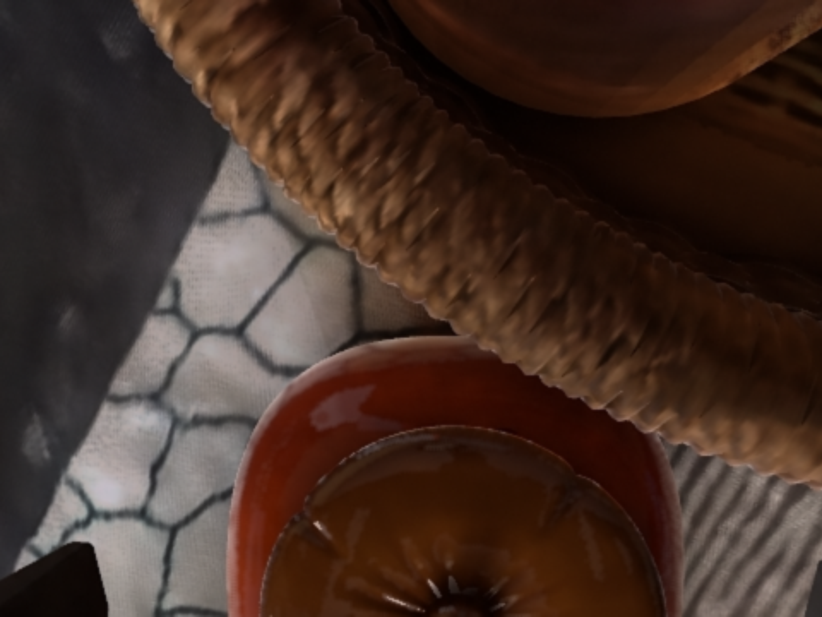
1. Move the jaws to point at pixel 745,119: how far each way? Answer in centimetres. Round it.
right by 6 centimetres; up by 5 centimetres
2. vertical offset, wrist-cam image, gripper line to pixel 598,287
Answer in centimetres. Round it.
up by 4 centimetres
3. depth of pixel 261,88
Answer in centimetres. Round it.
11 centimetres
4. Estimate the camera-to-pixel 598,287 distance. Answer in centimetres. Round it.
11 centimetres
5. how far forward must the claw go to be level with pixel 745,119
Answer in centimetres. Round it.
9 centimetres
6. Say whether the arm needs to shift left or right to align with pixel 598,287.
right
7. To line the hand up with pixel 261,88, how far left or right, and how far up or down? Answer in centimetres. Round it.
left by 3 centimetres; up by 6 centimetres
